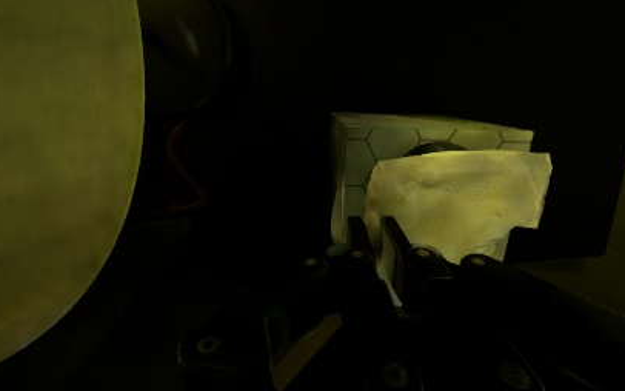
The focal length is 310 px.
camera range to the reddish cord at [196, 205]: 32.5 centimeters.
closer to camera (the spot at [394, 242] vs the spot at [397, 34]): The spot at [394, 242].
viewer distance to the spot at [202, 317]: 51.0 centimeters.
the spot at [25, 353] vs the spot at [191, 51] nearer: The spot at [191, 51].
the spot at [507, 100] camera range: 30.4 centimeters.
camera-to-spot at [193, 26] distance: 25.2 centimeters.
